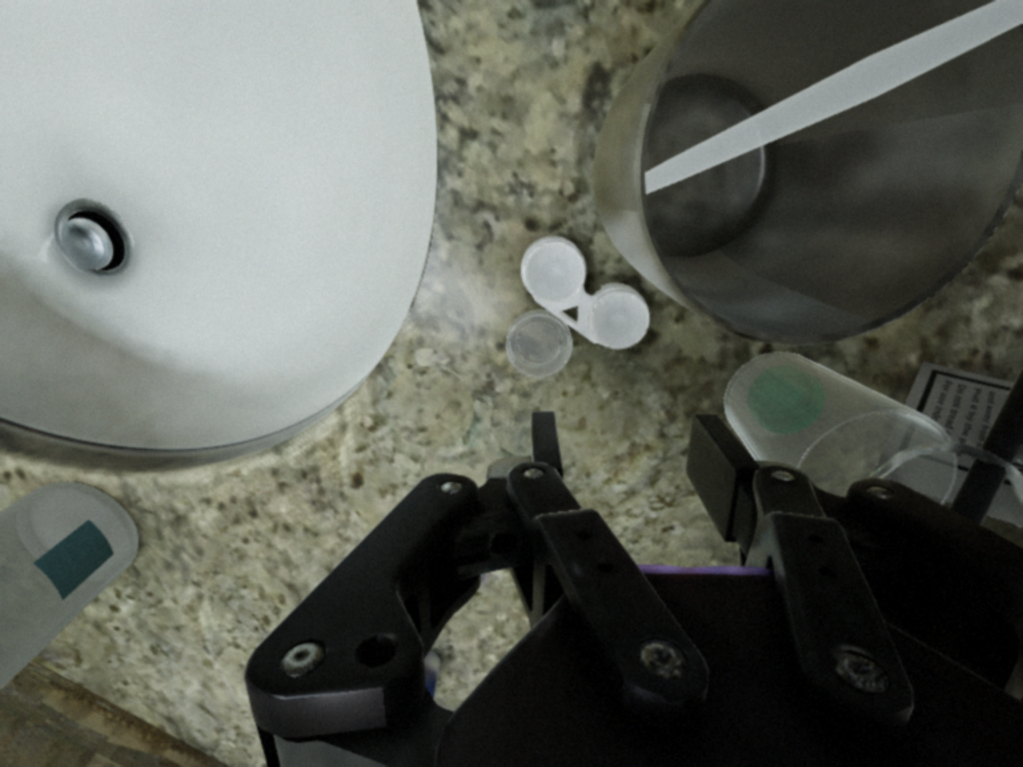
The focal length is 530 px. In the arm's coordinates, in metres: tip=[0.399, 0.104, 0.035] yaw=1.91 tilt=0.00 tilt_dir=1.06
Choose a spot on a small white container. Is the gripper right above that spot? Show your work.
Small white container: pixel (602, 325)
Where the gripper would land: (591, 362)
Gap right in the image ≈ 0.003 m
Gap up in the image ≈ 0.019 m
Image right, in the arm's axes = (cos(yaw), sin(yaw)) = (cos(1.91), sin(1.91)) = (-0.333, 0.943)
Image up, in the arm's axes = (-sin(yaw), cos(yaw)) = (-0.943, -0.333)
Move = gap right × image right + gap up × image up = 0.003 × (-0.333, 0.943) + 0.019 × (-0.943, -0.333) = (-0.019, -0.003) m
Target = tip + move = (0.399, 0.104) + (-0.019, -0.003) = (0.380, 0.101) m
Length of the move = √((-0.019)² + (-0.003)²) = 0.019 m
Lined up (within 0.02 m)? 0.019 < 0.02, so yes
